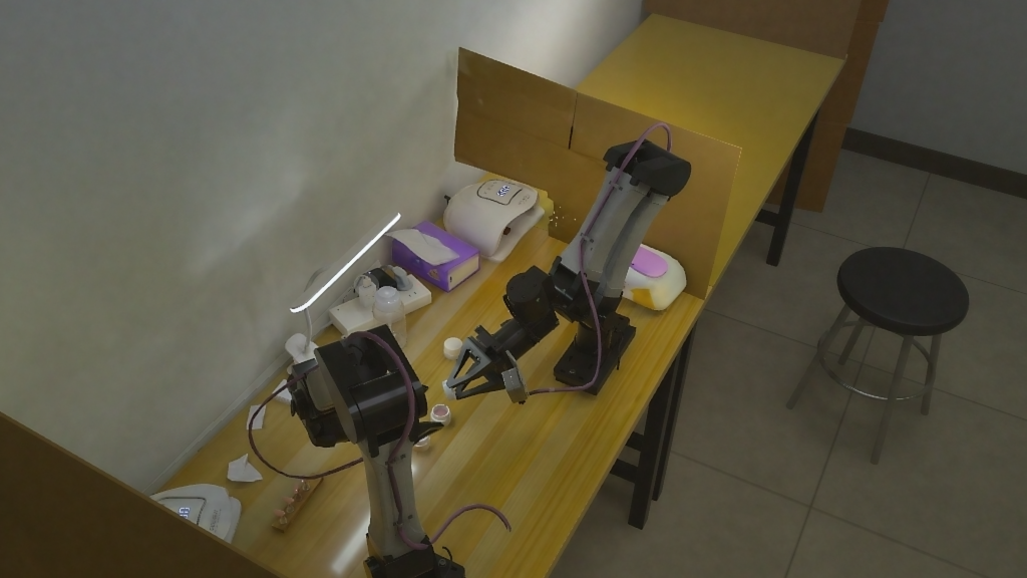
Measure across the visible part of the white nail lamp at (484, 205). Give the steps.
Real size ≈ 15.9 cm
Endpoints: (464, 187), (521, 237)
Size in pixels = sqrt((521 - 464)^2 + (237 - 187)^2) = 76 px
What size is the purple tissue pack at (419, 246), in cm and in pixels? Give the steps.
Real size ≈ 17.9 cm
Endpoints: (392, 231), (471, 275)
Size in pixels = sqrt((471 - 392)^2 + (275 - 231)^2) = 90 px
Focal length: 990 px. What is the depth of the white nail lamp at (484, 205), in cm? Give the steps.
Depth = focal length * real size / size in pixels = 990 * 15.9 / 76 = 207.1 cm
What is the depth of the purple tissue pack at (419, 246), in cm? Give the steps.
Depth = focal length * real size / size in pixels = 990 * 17.9 / 90 = 196.9 cm
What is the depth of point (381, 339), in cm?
112.9
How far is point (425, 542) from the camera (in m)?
1.269
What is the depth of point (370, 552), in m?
1.302
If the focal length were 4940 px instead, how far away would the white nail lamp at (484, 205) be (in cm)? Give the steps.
Depth = focal length * real size / size in pixels = 4940 * 15.9 / 76 = 1033.5 cm
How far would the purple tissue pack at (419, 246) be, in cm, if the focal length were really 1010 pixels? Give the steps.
Depth = focal length * real size / size in pixels = 1010 * 17.9 / 90 = 200.9 cm
